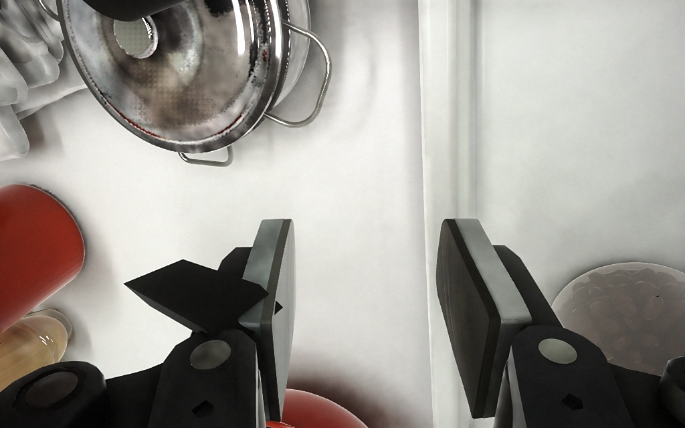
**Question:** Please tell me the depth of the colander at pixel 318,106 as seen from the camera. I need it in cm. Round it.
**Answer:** 18 cm, roughly.

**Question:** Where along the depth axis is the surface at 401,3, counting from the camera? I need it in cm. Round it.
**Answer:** Approximately 19 cm.

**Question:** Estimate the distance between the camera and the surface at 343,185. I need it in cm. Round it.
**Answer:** About 23 cm.

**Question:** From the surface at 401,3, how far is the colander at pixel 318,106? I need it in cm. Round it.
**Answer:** About 6 cm apart.

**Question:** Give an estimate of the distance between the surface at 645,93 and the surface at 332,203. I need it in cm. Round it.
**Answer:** About 14 cm apart.

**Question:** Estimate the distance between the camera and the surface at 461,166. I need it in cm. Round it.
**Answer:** Close to 19 cm.

